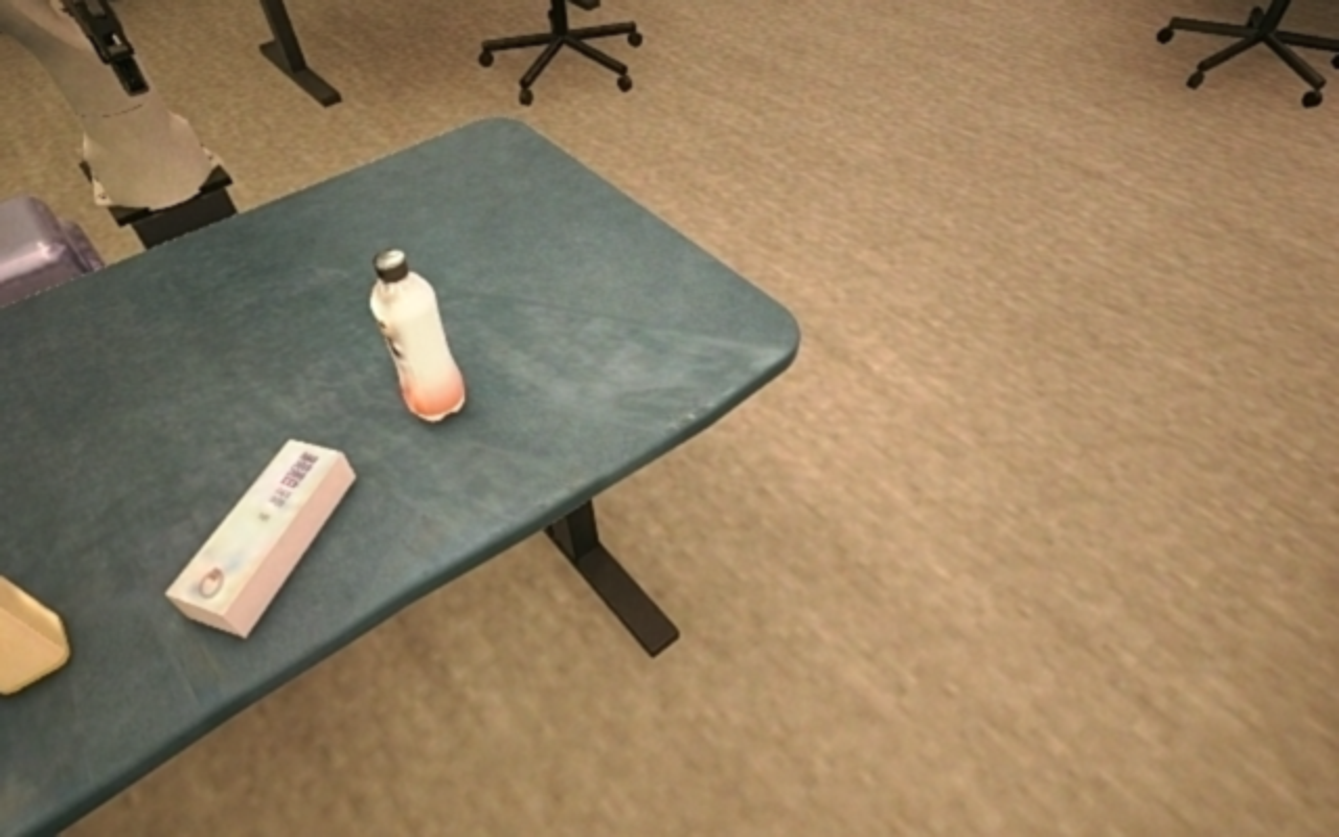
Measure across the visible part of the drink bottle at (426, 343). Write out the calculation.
True span ≈ 5.5 cm
Edge pixels: (393, 355), (445, 338)
Apparent span = √((445 − 393)² + (355 − 338)²) = 55 px
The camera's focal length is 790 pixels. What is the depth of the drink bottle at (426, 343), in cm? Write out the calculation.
Depth = focal length × true span / apparent span = 790 × 5.5 / 55 = 79.0 cm
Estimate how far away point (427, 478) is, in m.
0.853
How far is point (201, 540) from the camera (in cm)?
80.8
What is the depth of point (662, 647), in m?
1.492
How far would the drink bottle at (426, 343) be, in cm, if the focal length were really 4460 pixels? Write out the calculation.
Depth = focal length × true span / apparent span = 4460 × 5.5 / 55 = 446.0 cm
